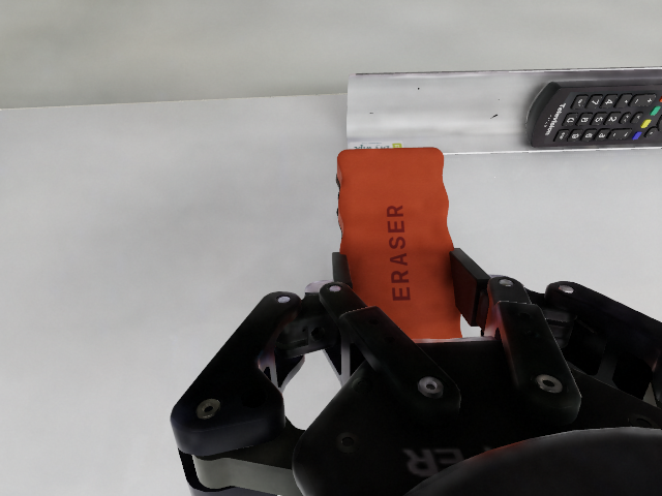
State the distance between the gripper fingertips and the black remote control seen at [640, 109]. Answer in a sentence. The black remote control seen at [640, 109] is 26.1 cm away.
